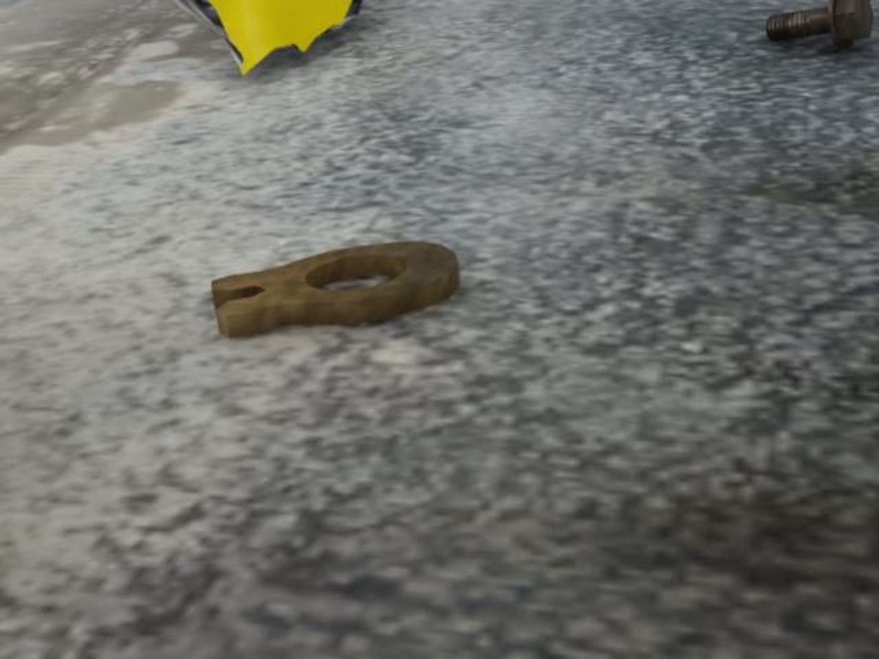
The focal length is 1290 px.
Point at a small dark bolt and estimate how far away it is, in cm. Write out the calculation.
Position in the image: (859, 21)
Opposite edges: (766, 24), (872, 24)
Size in the image = 872 - 766 = 106 px
Physical size ≈ 3.1 cm
Depth = focal length · physical size / size in the image = 1290 · 3.1 / 106 = 37.7 cm
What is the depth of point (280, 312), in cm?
26.1
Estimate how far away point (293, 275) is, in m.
0.271
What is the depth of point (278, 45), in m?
0.411
